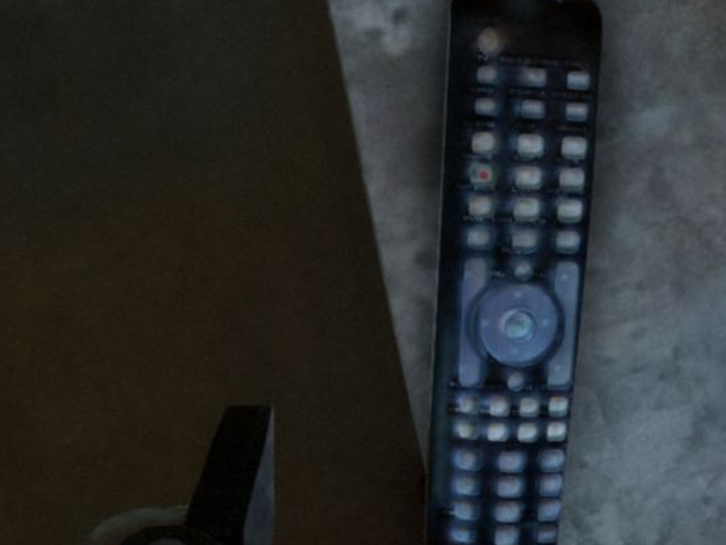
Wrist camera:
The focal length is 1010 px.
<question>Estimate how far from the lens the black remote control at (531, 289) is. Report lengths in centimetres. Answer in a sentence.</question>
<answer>From the viewpoint of this photo, the black remote control at (531, 289) is 31.2 cm away.</answer>
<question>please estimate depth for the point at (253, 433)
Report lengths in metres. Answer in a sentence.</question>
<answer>The distance between the lens and the point at (253, 433) is 0.141 m.</answer>
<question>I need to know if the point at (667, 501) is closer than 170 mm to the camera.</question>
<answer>no</answer>
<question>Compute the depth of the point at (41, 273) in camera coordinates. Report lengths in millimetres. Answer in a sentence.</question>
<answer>The point at (41, 273) is at a depth of 879 mm.</answer>
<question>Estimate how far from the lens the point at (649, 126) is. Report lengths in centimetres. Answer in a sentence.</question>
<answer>The point at (649, 126) sits 32.8 cm from the camera.</answer>
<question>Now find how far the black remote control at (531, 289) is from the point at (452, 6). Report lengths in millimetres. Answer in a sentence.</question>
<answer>In the real scene, the point at (452, 6) and the black remote control at (531, 289) are separated by 90 mm, point to point.</answer>
